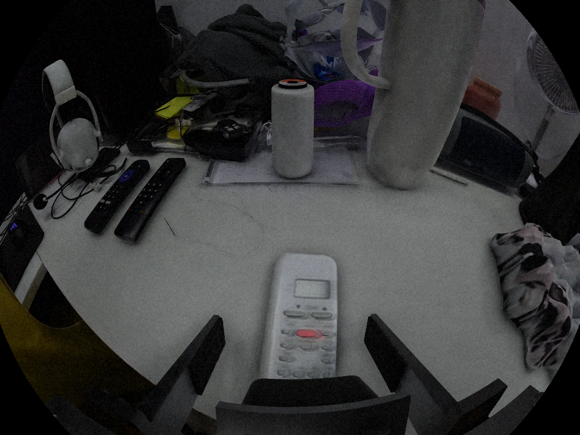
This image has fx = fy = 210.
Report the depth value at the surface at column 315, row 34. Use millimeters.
~280 millimetres.
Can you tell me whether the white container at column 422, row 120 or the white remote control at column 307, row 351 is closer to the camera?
The white remote control.
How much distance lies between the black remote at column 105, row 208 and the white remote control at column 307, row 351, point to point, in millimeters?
~288 millimetres.
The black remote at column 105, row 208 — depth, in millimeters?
~207 millimetres.
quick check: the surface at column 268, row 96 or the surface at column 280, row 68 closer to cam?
The surface at column 280, row 68.
